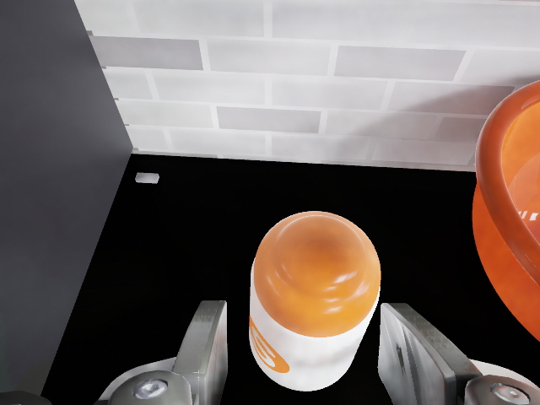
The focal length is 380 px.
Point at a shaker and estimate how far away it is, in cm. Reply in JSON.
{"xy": [334, 288], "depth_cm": 7.4}
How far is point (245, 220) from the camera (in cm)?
15.4
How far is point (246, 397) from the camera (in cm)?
11.5
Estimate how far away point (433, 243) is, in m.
0.148
